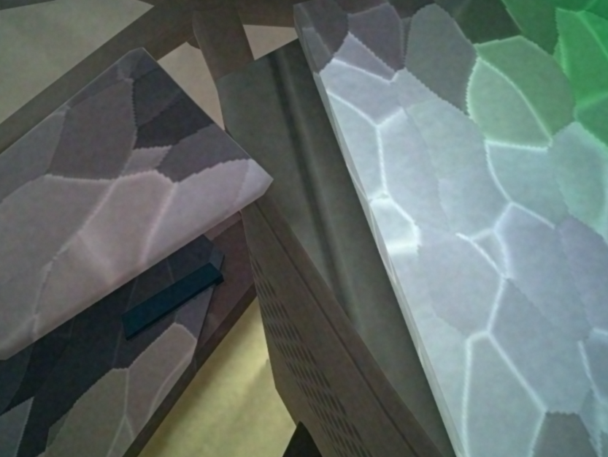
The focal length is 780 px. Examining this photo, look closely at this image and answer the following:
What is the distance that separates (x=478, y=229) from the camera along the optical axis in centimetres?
16.0

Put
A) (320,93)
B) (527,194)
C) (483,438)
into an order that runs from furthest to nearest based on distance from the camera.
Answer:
(320,93), (527,194), (483,438)

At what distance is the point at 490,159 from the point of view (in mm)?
170

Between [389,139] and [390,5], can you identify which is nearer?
[389,139]

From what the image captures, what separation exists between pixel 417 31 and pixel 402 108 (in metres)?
0.026

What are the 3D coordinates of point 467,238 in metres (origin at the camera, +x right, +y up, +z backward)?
(0.033, -0.002, -0.159)

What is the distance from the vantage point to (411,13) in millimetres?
197

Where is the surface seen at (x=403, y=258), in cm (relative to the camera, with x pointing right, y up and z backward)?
(2.0, -0.6, -15.7)

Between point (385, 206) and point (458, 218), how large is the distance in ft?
0.050

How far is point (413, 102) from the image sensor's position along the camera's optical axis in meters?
0.180

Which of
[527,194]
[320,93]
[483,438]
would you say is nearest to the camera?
[483,438]

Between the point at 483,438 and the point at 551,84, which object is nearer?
the point at 483,438

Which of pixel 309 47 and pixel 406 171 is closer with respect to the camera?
pixel 406 171

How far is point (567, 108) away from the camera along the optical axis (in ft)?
0.581

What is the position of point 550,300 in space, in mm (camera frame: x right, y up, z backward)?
(48, -14, -150)

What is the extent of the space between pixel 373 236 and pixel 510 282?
0.032 m

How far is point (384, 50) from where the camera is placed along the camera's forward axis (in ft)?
0.624

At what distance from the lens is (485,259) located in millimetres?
156

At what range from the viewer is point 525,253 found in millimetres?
156

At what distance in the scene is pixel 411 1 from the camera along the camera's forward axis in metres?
0.200

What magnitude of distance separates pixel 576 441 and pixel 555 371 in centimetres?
1.3

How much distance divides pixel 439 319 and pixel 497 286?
0.014m

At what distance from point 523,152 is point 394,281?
0.042 metres
